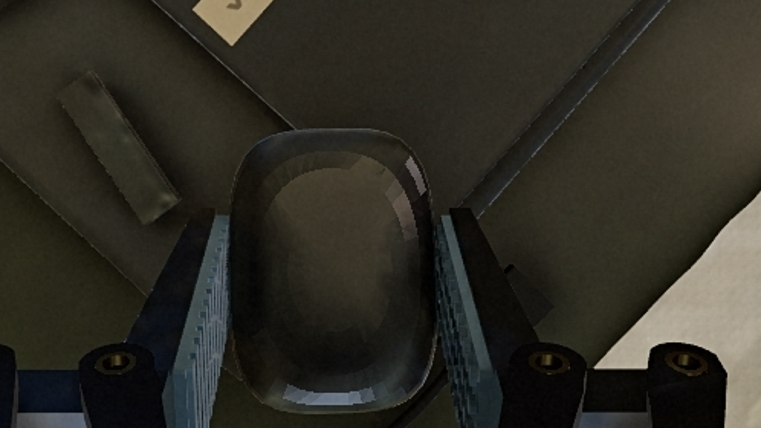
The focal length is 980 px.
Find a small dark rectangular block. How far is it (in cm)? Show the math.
Pixel: (123, 156)
Edges: (73, 81), (163, 213)
Span in pixels = sqrt((163 - 73)^2 + (213 - 81)^2) = 160 px
Actual span ≈ 4.2 cm
Depth = focal length * actual span / span in pixels = 980 * 4.2 / 160 = 25.7 cm
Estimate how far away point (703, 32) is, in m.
0.291
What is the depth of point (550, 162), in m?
0.287
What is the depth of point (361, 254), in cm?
20.2
